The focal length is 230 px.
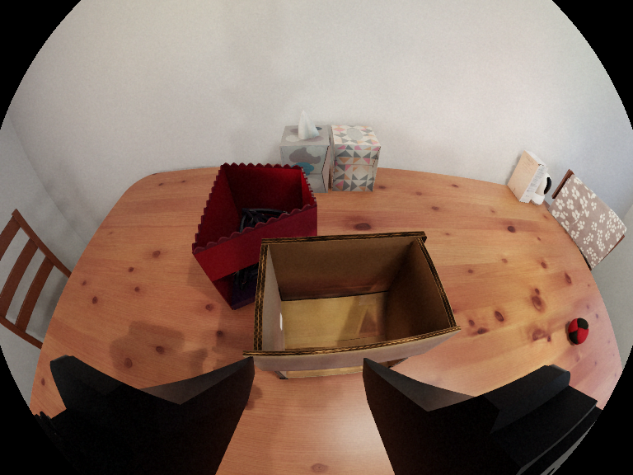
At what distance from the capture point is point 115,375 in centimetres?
23.4

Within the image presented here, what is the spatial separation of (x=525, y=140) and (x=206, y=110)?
37.64 inches

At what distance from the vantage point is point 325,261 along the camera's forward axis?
222 mm

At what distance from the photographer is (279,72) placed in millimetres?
433

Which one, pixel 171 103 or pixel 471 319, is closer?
pixel 471 319

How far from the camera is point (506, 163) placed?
0.548 metres

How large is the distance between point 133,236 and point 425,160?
2.660 ft

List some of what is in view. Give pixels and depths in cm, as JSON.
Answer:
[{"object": "tissue box", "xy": [362, 166], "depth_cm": 47.9}, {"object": "dark red container", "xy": [249, 202], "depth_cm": 38.8}, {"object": "patterned cloth", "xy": [569, 204], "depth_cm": 42.0}, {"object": "chair", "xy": [64, 271], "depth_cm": 58.8}, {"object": "brown cardboard box", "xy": [307, 332], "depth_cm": 28.2}]

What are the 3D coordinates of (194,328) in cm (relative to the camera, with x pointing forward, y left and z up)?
(31.2, 19.3, -14.5)

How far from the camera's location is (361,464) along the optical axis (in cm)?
18.7

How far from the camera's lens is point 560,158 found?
47.0 cm

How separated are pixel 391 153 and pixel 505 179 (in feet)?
1.479

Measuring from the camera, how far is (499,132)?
47.7 cm

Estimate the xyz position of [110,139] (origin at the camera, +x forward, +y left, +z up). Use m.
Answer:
(0.523, 0.717, 0.341)

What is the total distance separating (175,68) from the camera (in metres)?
0.396

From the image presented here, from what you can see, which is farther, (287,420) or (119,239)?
(119,239)

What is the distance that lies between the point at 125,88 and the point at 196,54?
0.880ft

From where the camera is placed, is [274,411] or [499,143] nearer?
[274,411]
